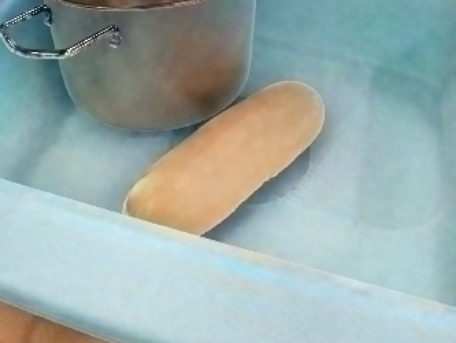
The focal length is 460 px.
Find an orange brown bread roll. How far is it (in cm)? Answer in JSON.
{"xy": [215, 185], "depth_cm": 15.4}
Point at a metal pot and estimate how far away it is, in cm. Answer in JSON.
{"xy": [155, 66], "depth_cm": 16.5}
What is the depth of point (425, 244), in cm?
16.8
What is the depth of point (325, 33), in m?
0.223
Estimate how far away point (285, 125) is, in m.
0.171
